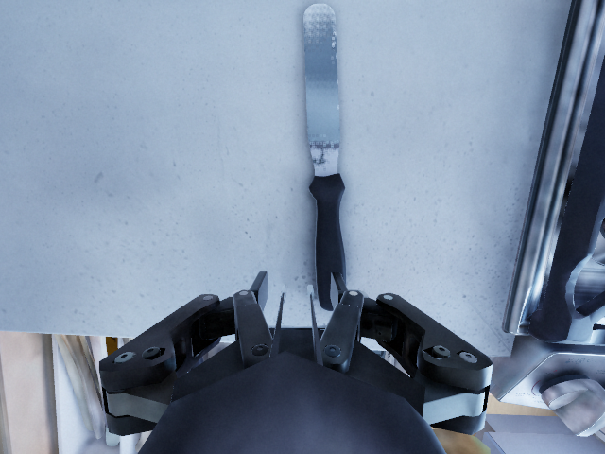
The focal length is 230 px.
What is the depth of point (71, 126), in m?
0.21
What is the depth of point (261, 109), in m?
0.21
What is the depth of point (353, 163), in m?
0.23
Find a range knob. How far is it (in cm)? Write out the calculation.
Position in the image: (568, 399)
Opposite edges: (560, 417), (597, 382)
Apparent size = sqrt((597 - 560)^2 + (417 - 382)^2) = 51 px
True size ≈ 5.4 cm
Depth = focal length * true size / apparent size = 230 * 5.4 / 51 = 24.4 cm
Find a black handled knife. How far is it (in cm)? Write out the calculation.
Position in the image: (329, 129)
Opposite edges: (321, 3), (330, 311)
Apparent size = sqrt((330 - 321)^2 + (311 - 3)^2) = 308 px
True size ≈ 27.8 cm
Depth = focal length * true size / apparent size = 230 * 27.8 / 308 = 20.8 cm
